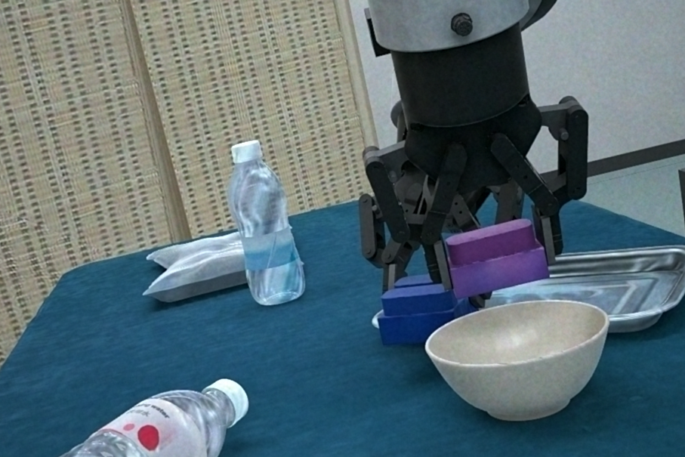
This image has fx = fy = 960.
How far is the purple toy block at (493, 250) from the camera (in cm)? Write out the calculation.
Real size ≈ 4.3 cm
Endpoints: (488, 226), (503, 288)
Apparent size = √((503 − 488)² + (288 − 226)²) = 64 px
Depth = focal length × real size ÷ apparent size = 960 × 4.3 ÷ 64 = 64.5 cm
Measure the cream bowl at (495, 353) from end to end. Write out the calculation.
Real size ≈ 10.1 cm
Endpoints: (440, 373), (602, 350)
Apparent size = √((602 − 440)² + (373 − 350)²) = 164 px
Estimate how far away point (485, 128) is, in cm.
57.1
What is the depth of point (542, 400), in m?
0.59
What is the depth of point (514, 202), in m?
0.74
